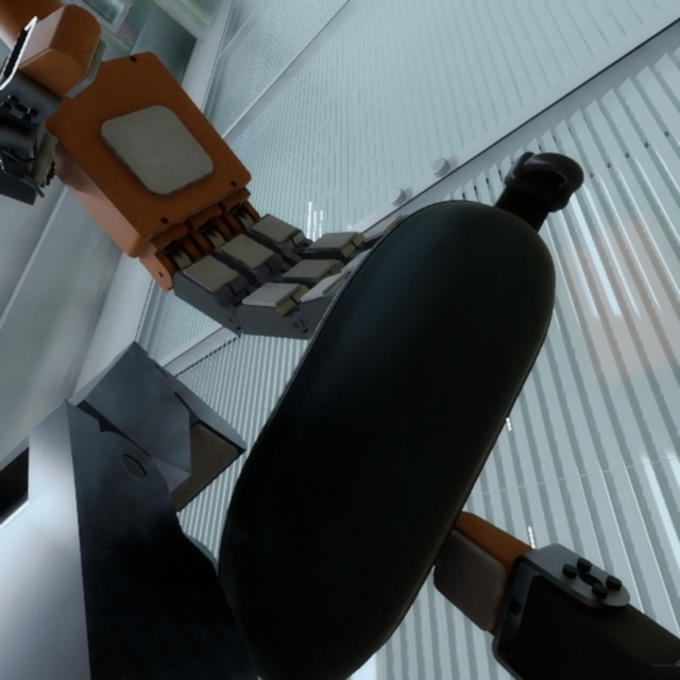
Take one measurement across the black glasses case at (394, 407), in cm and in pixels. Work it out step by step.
True span ≈ 6.5 cm
Opposite edges: (299, 360), (489, 455)
Span in pixels = sqrt((489 - 299)^2 + (455 - 360)^2) = 212 px
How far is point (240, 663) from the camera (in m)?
0.053
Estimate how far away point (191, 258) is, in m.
0.347
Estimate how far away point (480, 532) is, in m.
0.156
